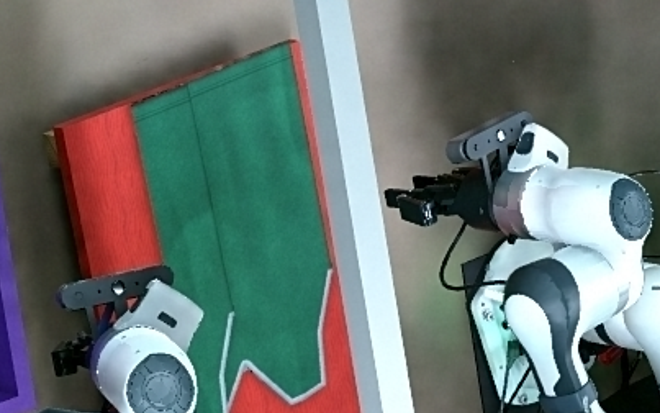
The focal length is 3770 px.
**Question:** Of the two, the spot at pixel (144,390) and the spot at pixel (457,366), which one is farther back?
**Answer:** The spot at pixel (457,366)

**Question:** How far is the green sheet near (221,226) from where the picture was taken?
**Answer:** About 447 centimetres

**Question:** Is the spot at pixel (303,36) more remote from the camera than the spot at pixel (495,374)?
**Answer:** No

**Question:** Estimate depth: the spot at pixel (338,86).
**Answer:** About 308 centimetres

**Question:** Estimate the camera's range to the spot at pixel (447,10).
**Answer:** About 477 centimetres

